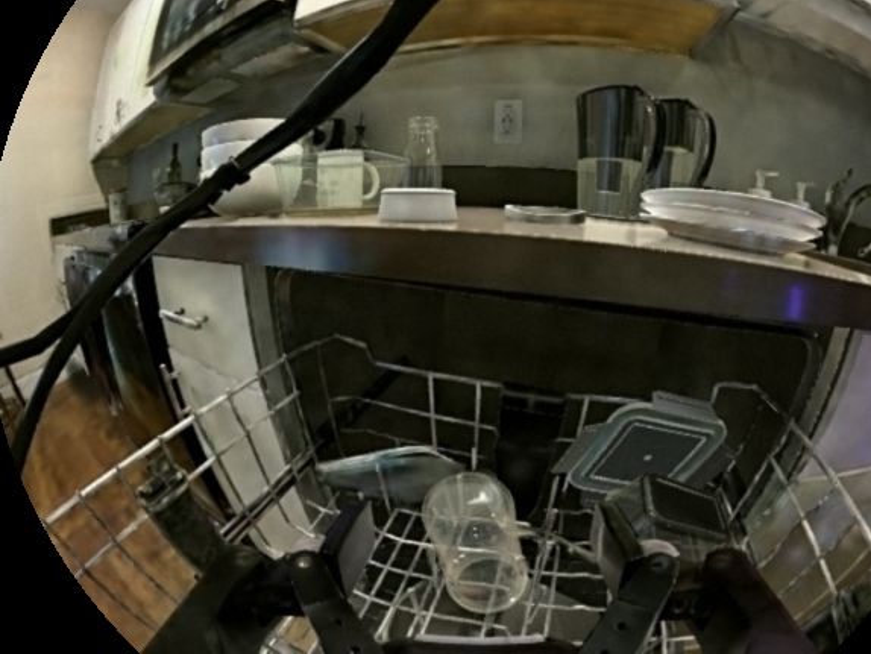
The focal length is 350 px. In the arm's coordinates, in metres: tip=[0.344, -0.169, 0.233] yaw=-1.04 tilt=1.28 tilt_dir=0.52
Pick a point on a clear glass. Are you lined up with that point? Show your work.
Clear glass: at (490, 545)
Spot straight below the gripper: (472, 644)
Gap right in the image ≈ 0.008 m
Gap up in the image ≈ 0.032 m
Image right, in the arm's axes = (cos(yaw), sin(yaw)) = (cos(-1.04), sin(-1.04)) = (0.506, -0.862)
Image up, in the arm's axes = (-sin(yaw), cos(yaw)) = (0.862, 0.506)
Move = gap right × image right + gap up × image up = 0.008 × (0.506, -0.862) + 0.032 × (0.862, 0.506) = (0.032, 0.009) m
Goal = tip + move = (0.344, -0.169) + (0.032, 0.009) = (0.376, -0.160) m
Length of the move = √(0.032² + 0.009²) = 0.033 m
Lined up (within 0.02 m)? 0.033 ≥ 0.02, so no
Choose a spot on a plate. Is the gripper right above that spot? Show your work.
Plate: at (735, 237)
Spot straight below the gripper: (472, 644)
Gap right in the image ≈ 0.199 m
Gap up in the image ≈ 0.135 m
Image right, in the arm's axes = (cos(yaw), sin(yaw)) = (cos(-1.04), sin(-1.04)) = (0.506, -0.862)
Image up, in the arm's axes = (-sin(yaw), cos(yaw)) = (0.862, 0.506)
Move = gap right × image right + gap up × image up = 0.199 × (0.506, -0.862) + 0.135 × (0.862, 0.506) = (0.217, -0.103) m
Goal = tip + move = (0.344, -0.169) + (0.217, -0.103) = (0.561, -0.272) m
Length of the move = √(0.217² + (-0.103)²) = 0.240 m
Lined up (within 0.02 m)? 0.240 ≥ 0.02, so no
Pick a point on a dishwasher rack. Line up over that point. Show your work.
Dishwasher rack: at (170, 513)
Spot straight below the gripper: (472, 644)
Gap right in the image ≈ -0.239 m
Gap up in the image ≈ 0.001 m
Image right, in the arm's axes = (cos(yaw), sin(yaw)) = (cos(-1.04), sin(-1.04)) = (0.506, -0.862)
Image up, in the arm's axes = (-sin(yaw), cos(yaw)) = (0.862, 0.506)
Move = gap right × image right + gap up × image up = -0.239 × (0.506, -0.862) + 0.001 × (0.862, 0.506) = (-0.120, 0.207) m
Goal = tip + move = (0.344, -0.169) + (-0.120, 0.207) = (0.224, 0.038) m
Length of the move = √((-0.120)² + 0.207²) = 0.239 m
Already lined up (within 0.02 m)? 0.239 ≥ 0.02, so no
